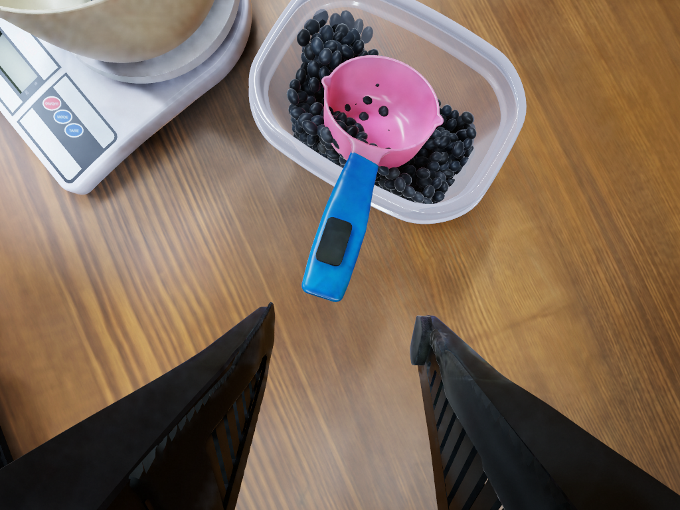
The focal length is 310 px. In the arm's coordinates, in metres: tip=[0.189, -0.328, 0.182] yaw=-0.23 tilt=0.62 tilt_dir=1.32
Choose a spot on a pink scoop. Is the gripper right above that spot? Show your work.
Pink scoop: at (409, 96)
Where the gripper would land: (342, 295)
Error right in the image ~ 0.040 m
Error up in the image ~ 0.145 m
Image right, in the arm's axes = (cos(yaw), sin(yaw)) = (cos(-0.23), sin(-0.23)) = (0.974, -0.228)
Image up, in the arm's axes = (-sin(yaw), cos(yaw)) = (0.228, 0.974)
Move = error right * image right + error up * image up = 0.040 * (0.974, -0.228) + 0.145 * (0.228, 0.974) = (0.072, 0.132) m
New position = tip + move = (0.189, -0.328) + (0.072, 0.132) = (0.261, -0.196) m
Distance to move = sqrt(0.072**2 + 0.132**2) = 0.150 m
Lined up (within 0.02 m)? 0.150 >= 0.02, so no
